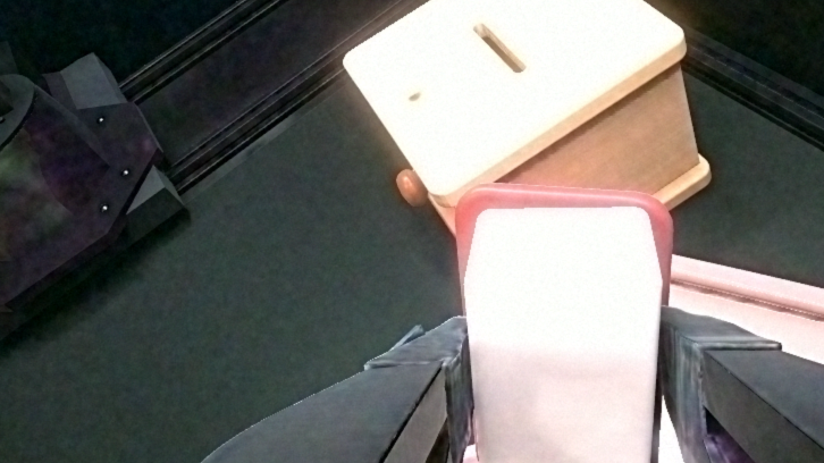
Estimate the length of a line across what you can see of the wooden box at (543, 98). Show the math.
Real size ≈ 14.9 cm
Opposite edges: (407, 160), (684, 36)
Apparent size = sqrt((684 - 407)^2 + (160 - 36)^2) = 303 px
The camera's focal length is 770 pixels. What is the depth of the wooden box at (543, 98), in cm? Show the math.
Depth = focal length * real size / apparent size = 770 * 14.9 / 303 = 37.9 cm
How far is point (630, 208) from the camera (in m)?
0.138
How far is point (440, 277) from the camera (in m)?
0.486
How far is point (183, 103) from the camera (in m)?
0.708
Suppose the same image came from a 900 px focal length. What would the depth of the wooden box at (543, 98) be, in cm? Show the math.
Depth = focal length * real size / apparent size = 900 * 14.9 / 303 = 44.3 cm
